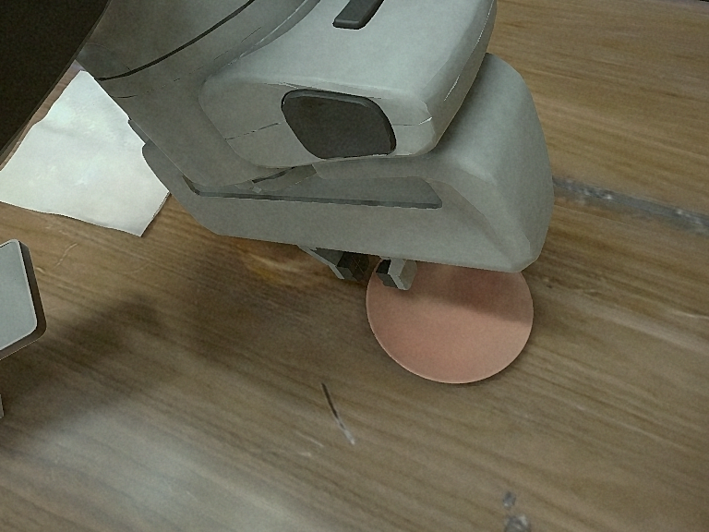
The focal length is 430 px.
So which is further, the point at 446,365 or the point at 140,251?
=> point at 140,251
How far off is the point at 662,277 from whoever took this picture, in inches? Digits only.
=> 10.8
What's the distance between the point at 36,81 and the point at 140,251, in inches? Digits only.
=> 9.3
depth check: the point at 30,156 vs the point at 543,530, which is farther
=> point at 30,156
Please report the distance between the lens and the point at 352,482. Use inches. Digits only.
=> 9.0
